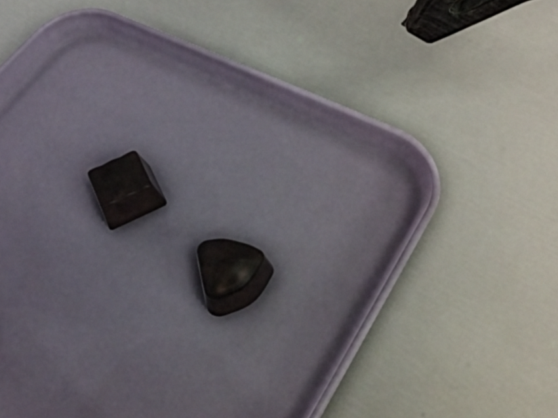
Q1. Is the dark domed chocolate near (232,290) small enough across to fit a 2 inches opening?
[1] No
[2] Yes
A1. 2

